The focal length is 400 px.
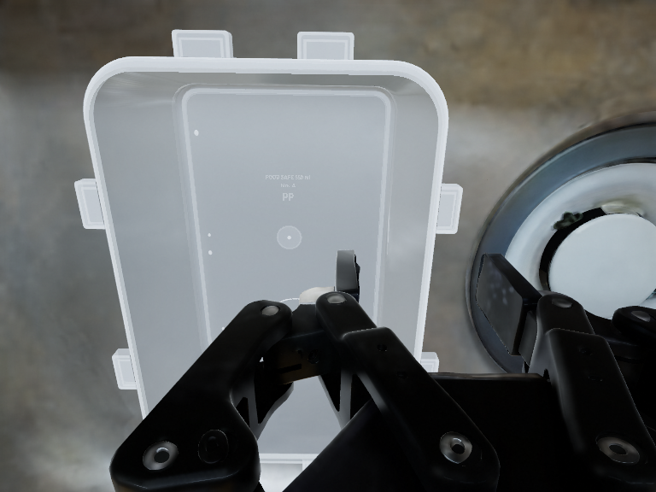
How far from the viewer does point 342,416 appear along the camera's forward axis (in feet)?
0.33

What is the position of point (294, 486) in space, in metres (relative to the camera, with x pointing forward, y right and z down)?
(0.067, -0.006, 0.040)

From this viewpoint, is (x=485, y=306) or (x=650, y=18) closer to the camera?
(x=485, y=306)

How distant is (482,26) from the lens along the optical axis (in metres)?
0.19

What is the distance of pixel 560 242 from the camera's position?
0.895 ft

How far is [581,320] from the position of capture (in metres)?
0.11

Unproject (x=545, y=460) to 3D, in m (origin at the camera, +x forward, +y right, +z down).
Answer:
(0.071, 0.038, 0.038)

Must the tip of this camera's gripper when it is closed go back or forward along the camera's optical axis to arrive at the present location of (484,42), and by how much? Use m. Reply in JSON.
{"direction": "forward", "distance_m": 0.029}

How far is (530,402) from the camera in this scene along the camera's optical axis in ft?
0.27

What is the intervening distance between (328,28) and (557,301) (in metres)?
0.16

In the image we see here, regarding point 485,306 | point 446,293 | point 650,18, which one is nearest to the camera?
point 485,306

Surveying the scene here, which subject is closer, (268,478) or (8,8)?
(8,8)

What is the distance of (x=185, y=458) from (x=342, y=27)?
0.629 feet

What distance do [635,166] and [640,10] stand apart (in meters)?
0.10

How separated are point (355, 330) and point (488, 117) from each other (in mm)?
159

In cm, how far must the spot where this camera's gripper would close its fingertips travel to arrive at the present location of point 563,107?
12.1

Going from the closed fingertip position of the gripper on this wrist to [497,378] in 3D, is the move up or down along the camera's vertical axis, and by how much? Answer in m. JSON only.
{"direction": "down", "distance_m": 0.019}

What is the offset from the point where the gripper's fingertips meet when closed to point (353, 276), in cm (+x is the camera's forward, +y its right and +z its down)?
(-3.1, -2.7, 0.0)

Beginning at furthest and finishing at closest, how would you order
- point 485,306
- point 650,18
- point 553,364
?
point 650,18, point 485,306, point 553,364

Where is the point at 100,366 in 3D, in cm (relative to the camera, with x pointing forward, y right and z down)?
(26.5, -14.9, 7.9)

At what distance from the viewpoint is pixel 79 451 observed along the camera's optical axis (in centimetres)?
27.3

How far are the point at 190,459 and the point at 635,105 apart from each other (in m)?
0.25

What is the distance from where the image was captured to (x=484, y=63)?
0.20 meters

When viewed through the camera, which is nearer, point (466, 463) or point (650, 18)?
point (466, 463)

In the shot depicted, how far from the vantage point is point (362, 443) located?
76mm

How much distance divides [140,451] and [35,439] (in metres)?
0.27

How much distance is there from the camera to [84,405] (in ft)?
0.89
